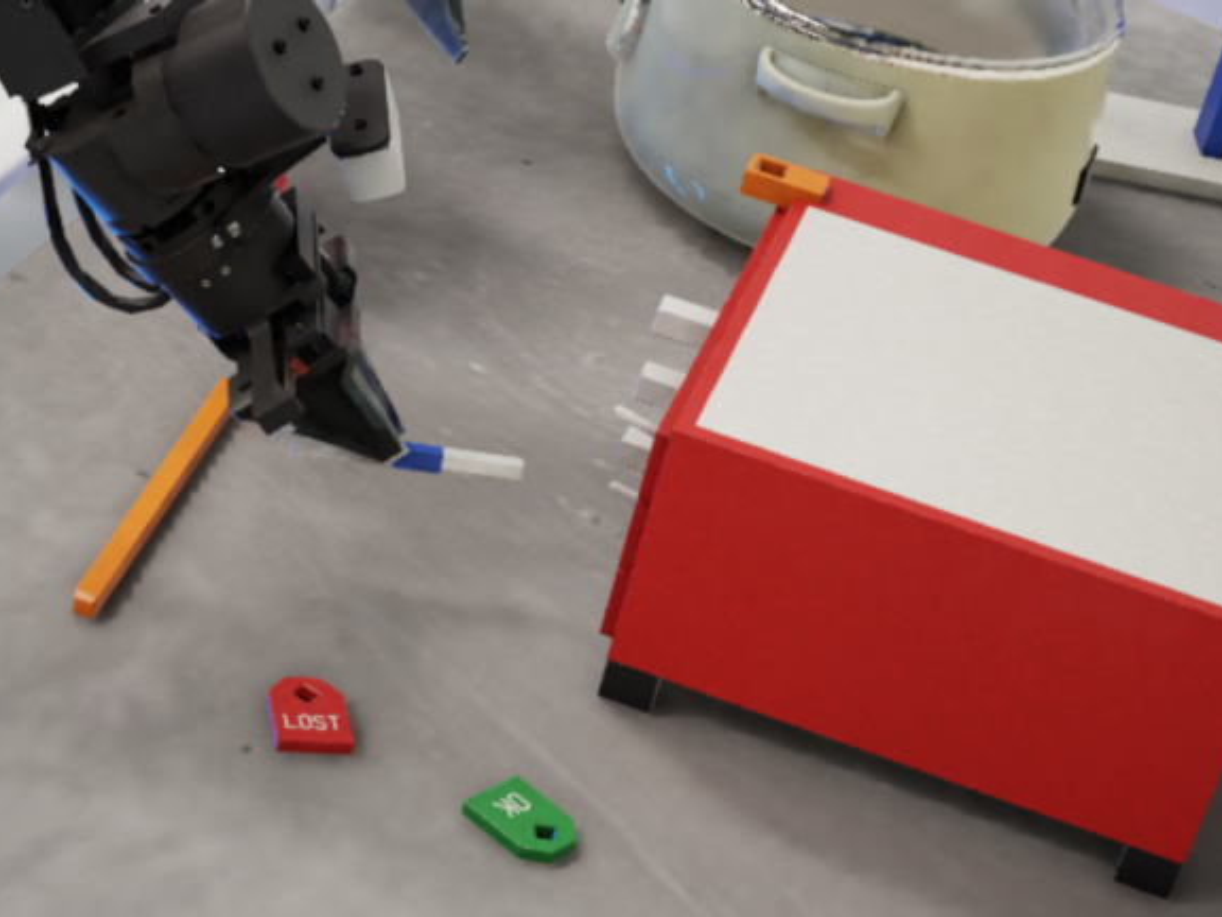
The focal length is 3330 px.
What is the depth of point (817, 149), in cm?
162.6
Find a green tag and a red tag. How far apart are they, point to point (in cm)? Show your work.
Green tag: at (514, 809), depth ≈ 127.3 cm
Red tag: at (312, 720), depth ≈ 129.4 cm
Difference across the image ≈ 8.4 cm
Depth difference = 129.4 - 127.3 = 2.1 cm
Distance = √(difference across the image² + depth difference²) = √(8.4² + 2.1²) = 8.7 cm
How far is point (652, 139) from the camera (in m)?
1.686
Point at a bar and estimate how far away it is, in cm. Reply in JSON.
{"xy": [121, 540], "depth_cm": 136.2}
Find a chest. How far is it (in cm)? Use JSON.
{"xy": [1042, 512], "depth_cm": 128.4}
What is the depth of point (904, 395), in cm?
133.8
